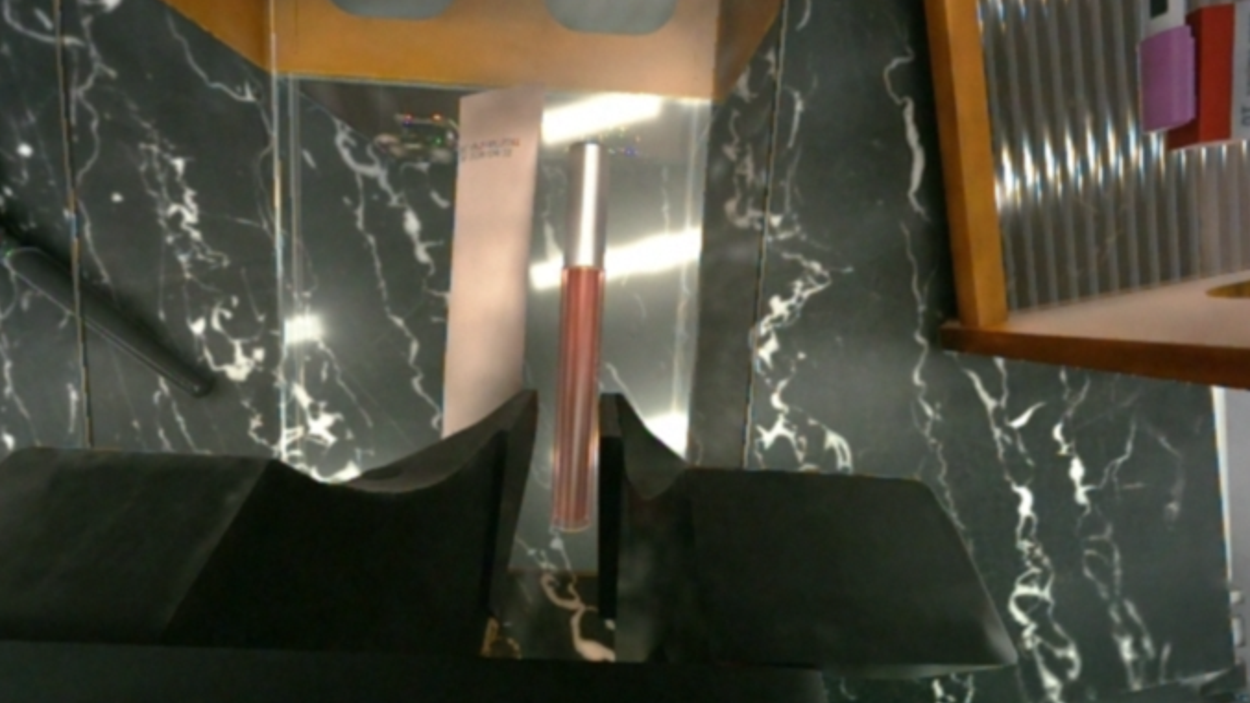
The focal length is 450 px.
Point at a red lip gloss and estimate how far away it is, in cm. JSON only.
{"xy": [576, 416], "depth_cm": 15.2}
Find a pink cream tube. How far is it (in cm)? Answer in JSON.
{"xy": [479, 392], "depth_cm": 14.1}
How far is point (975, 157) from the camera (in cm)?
21.3
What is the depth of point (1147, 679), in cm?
27.5
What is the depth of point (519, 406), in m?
0.124
